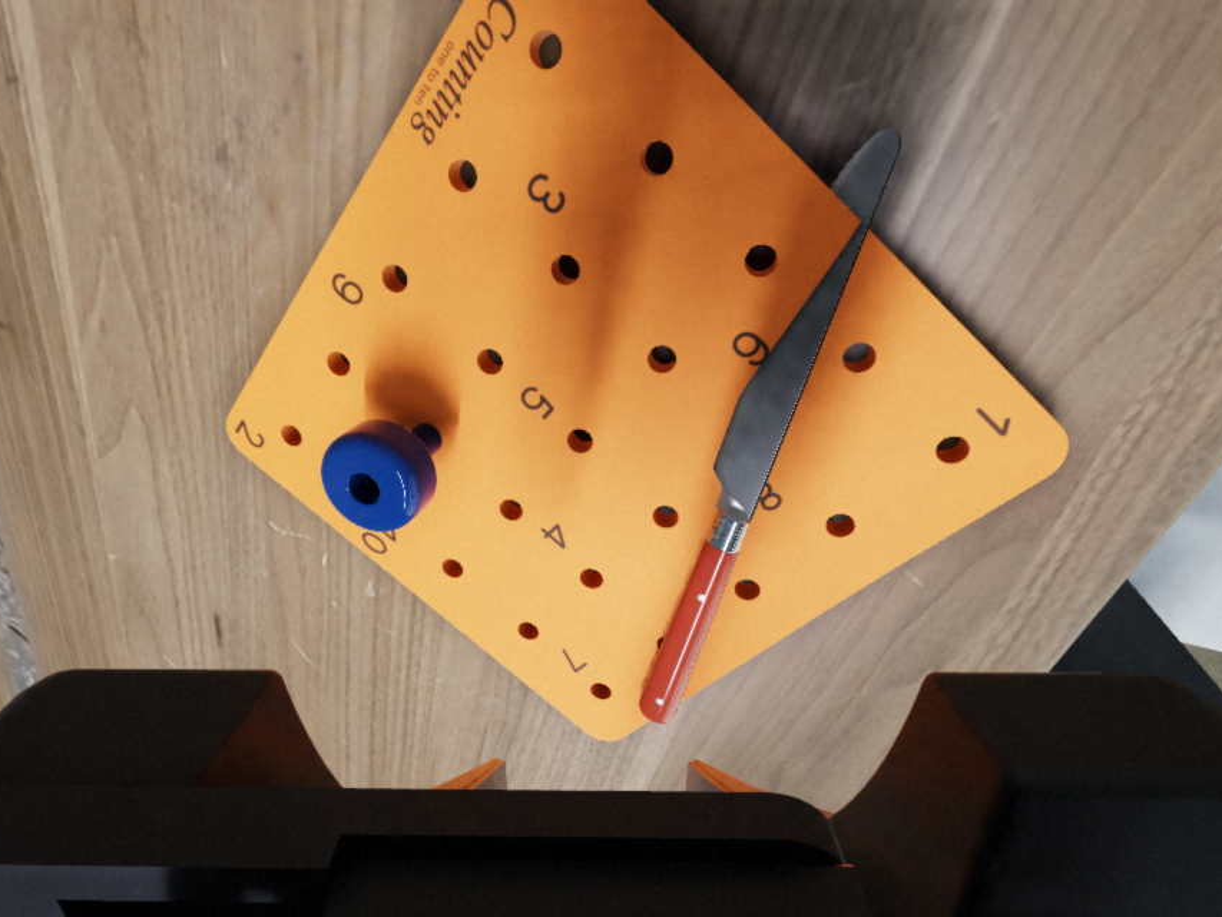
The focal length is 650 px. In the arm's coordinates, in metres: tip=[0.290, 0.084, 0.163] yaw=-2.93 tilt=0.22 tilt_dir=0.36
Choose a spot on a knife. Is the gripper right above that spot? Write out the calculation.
Knife: pixel (686, 635)
Going straight down, the gripper lands at: (649, 552)
Gap right in the picture ≈ 0.016 m
Gap up in the picture ≈ -0.026 m
Picture right, in the arm's axes = (cos(yaw), sin(yaw)) = (cos(-2.93), sin(-2.93)) = (-0.978, -0.210)
Picture up, in the arm's axes = (-sin(yaw), cos(yaw)) = (0.210, -0.978)
Move = gap right × picture right + gap up × picture up = 0.016 × (-0.978, -0.210) + (-0.026) × (0.210, -0.978) = (-0.021, 0.022) m
Target = tip + move = (0.290, 0.084) + (-0.021, 0.022) = (0.269, 0.106) m
Distance to move = √((-0.021)² + 0.022²) = 0.030 m
Lined up (within 0.02 m)? 0.030 ≥ 0.02, so no
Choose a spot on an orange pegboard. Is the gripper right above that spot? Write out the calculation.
Orange pegboard: pixel (599, 662)
Going straight down, the gripper lands at: (649, 552)
Gap right in the picture ≈ -0.018 m
Gap up in the picture ≈ -0.054 m
Picture right, in the arm's axes = (cos(yaw), sin(yaw)) = (cos(-2.93), sin(-2.93)) = (-0.978, -0.210)
Picture up, in the arm's axes = (-sin(yaw), cos(yaw)) = (0.210, -0.978)
Move = gap right × picture right + gap up × picture up = -0.018 × (-0.978, -0.210) + (-0.054) × (0.210, -0.978) = (0.006, 0.057) m
Target = tip + move = (0.290, 0.084) + (0.006, 0.057) = (0.296, 0.141) m
Distance to move = √(0.006² + 0.057²) = 0.057 m
Lined up (within 0.02 m)? 0.057 ≥ 0.02, so no
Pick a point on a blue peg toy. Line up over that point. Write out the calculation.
Blue peg toy: pixel (384, 462)
Going straight down, the gripper lands at: (649, 552)
Gap right in the picture ≈ -0.073 m
Gap up in the picture ≈ 0.049 m
Picture right, in the arm's axes = (cos(yaw), sin(yaw)) = (cos(-2.93), sin(-2.93)) = (-0.978, -0.210)
Picture up, in the arm's axes = (-sin(yaw), cos(yaw)) = (0.210, -0.978)
Move = gap right × picture right + gap up × picture up = -0.073 × (-0.978, -0.210) + 0.049 × (0.210, -0.978) = (0.082, -0.033) m
Target = tip + move = (0.290, 0.084) + (0.082, -0.033) = (0.372, 0.051) m
Distance to move = √(0.082² + (-0.033)²) = 0.088 m
Lined up already (within 0.02 m)? 0.088 ≥ 0.02, so no
